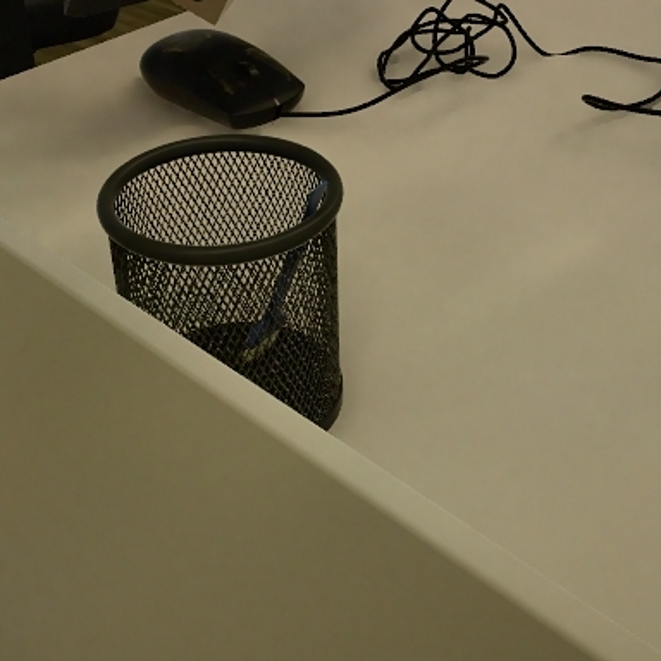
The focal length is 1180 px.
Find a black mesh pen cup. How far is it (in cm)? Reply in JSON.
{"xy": [327, 396], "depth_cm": 47.0}
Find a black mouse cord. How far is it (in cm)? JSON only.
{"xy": [386, 83], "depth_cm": 70.7}
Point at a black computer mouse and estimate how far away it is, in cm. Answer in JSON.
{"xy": [219, 61], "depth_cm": 68.6}
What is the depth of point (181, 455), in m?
0.191
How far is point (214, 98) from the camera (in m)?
0.672
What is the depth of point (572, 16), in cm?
78.5
